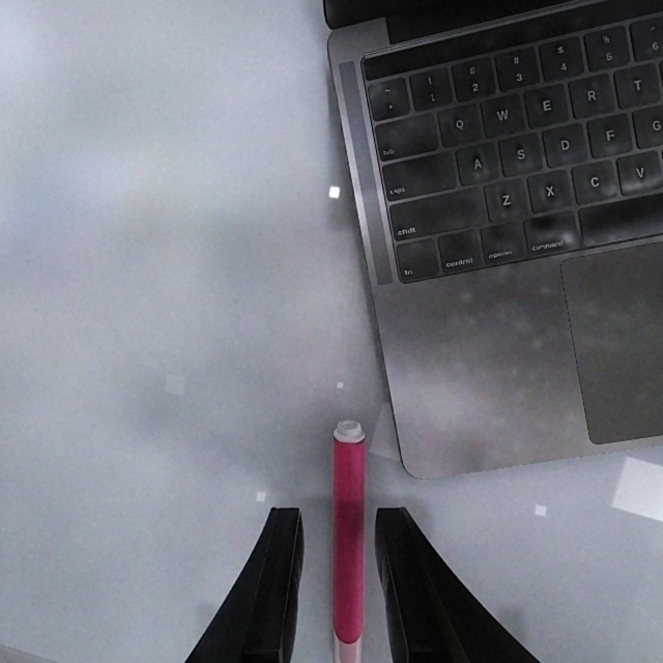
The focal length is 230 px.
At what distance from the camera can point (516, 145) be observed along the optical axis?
0.101 metres

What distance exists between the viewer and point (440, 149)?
10.3 centimetres

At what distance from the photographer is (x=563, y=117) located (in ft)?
0.327

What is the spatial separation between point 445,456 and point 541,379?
53 mm

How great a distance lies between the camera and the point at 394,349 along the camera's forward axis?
105mm

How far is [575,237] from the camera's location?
0.329ft

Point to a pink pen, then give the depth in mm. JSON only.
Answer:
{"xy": [350, 531], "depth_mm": 104}

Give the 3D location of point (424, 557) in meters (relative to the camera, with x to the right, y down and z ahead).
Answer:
(0.030, 0.072, 0.075)

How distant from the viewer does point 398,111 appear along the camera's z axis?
0.103 m

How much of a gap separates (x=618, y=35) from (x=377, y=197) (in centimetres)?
11.9

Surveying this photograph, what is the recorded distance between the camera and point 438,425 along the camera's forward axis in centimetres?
10.5

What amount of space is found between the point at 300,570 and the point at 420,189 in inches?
6.29

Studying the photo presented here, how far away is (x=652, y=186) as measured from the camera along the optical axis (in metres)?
0.098

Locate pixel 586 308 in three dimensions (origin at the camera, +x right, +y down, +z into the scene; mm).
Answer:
(110, -10, 100)

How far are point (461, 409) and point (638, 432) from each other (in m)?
0.075
